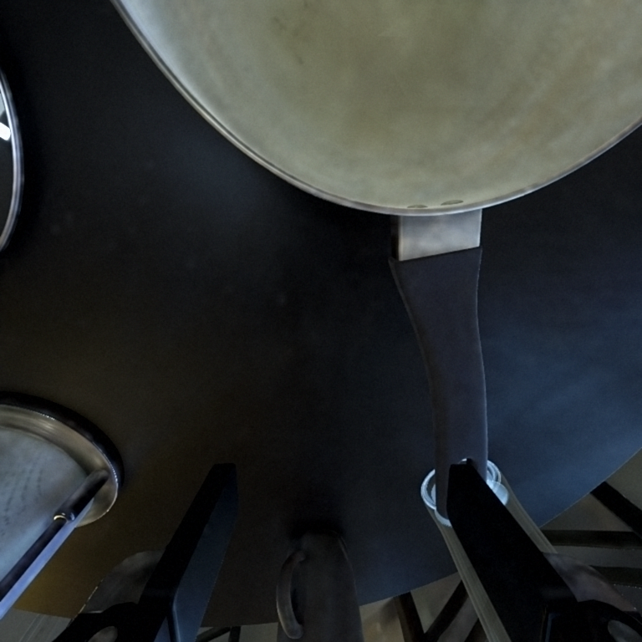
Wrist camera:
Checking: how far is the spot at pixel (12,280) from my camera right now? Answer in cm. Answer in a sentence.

Seen from the camera, the spot at pixel (12,280) lies at a depth of 18.2 cm.

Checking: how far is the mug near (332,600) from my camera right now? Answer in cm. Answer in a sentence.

Seen from the camera, the mug near (332,600) lies at a depth of 24.5 cm.

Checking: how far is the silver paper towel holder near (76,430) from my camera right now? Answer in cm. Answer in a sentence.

Seen from the camera, the silver paper towel holder near (76,430) lies at a depth of 22.1 cm.

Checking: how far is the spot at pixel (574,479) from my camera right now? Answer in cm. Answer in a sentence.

Seen from the camera, the spot at pixel (574,479) lies at a depth of 30.5 cm.

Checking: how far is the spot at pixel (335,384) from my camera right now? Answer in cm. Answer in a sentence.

Seen from the camera, the spot at pixel (335,384) lies at a depth of 23.2 cm.

